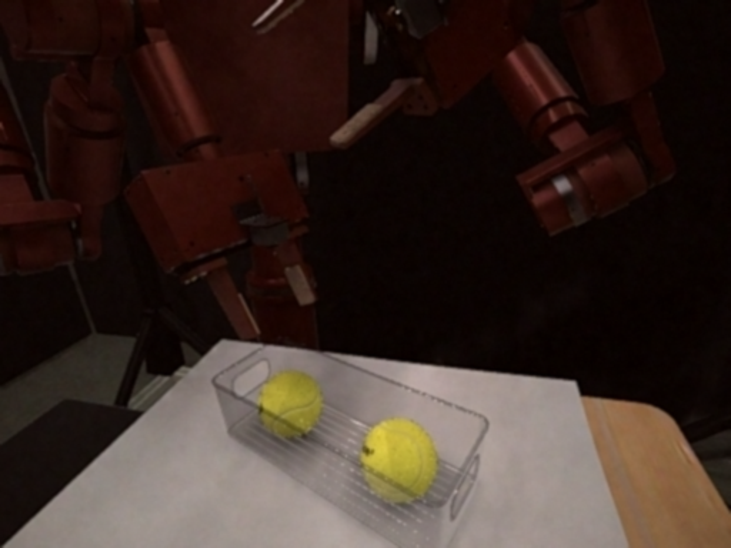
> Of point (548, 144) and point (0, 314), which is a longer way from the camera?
point (0, 314)
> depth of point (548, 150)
53.6 cm
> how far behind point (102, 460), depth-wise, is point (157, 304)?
116.3 cm
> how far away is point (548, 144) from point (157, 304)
150.5 cm
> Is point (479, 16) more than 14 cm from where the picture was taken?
yep
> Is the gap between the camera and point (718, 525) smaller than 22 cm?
nope
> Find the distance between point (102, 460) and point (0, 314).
175.5 cm
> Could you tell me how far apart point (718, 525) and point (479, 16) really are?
45.5 cm
